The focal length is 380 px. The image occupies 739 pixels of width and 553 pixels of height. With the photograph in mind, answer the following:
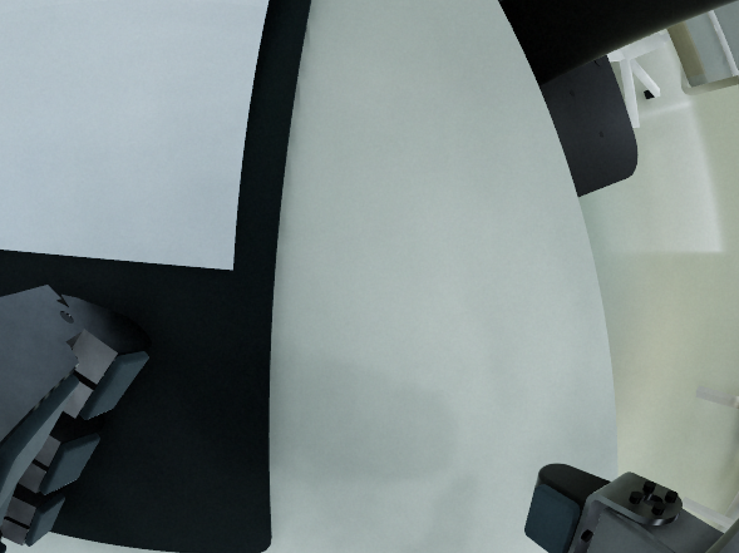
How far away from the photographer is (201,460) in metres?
0.108

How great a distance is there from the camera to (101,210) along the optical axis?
94 millimetres

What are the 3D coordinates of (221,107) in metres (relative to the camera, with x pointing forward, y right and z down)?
(0.102, -0.045, -0.052)

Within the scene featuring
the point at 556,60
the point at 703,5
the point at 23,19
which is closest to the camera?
the point at 23,19

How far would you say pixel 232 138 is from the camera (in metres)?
0.104

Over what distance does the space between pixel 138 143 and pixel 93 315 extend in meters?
0.053

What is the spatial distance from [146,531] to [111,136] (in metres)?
0.138

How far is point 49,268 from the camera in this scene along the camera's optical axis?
0.090 meters

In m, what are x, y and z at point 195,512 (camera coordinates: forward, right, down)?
(0.108, -0.062, 0.084)

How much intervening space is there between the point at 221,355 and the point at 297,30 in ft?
0.361

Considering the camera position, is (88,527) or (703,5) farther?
(703,5)

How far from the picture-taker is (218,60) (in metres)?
0.098

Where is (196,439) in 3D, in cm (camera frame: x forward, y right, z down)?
(10.7, -5.7, 5.3)

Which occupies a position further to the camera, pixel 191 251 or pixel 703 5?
pixel 703 5

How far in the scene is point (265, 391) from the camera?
0.114 metres

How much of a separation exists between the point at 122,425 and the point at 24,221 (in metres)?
0.074

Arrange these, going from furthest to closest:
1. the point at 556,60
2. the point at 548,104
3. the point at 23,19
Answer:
the point at 548,104 > the point at 556,60 > the point at 23,19

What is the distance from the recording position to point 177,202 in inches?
3.99

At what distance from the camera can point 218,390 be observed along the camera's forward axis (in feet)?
0.358

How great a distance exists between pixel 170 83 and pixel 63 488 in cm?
13.8

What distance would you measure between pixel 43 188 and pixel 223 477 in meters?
0.113

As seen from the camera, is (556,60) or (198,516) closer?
(198,516)

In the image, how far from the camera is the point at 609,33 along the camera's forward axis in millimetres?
339
